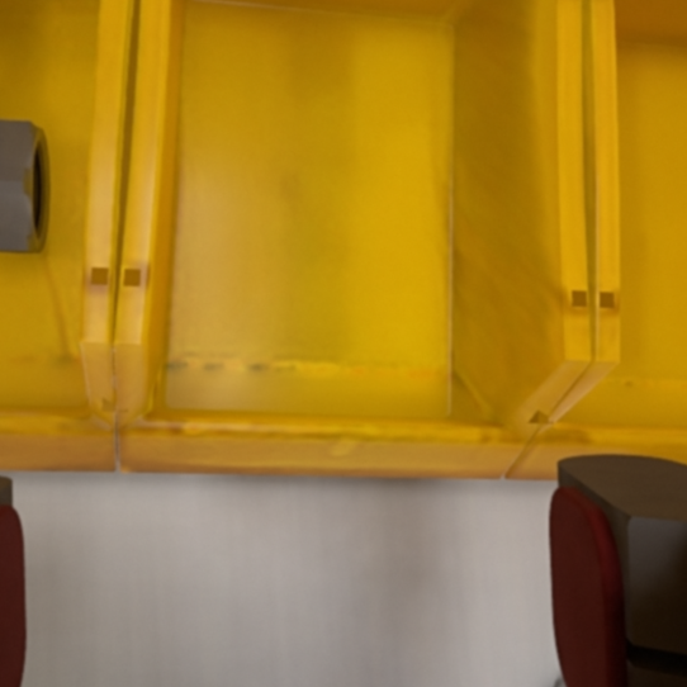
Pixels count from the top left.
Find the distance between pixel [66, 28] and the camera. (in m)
0.276
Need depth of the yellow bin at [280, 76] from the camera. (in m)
0.290
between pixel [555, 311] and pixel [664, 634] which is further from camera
pixel [555, 311]
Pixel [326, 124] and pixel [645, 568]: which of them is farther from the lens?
pixel [326, 124]
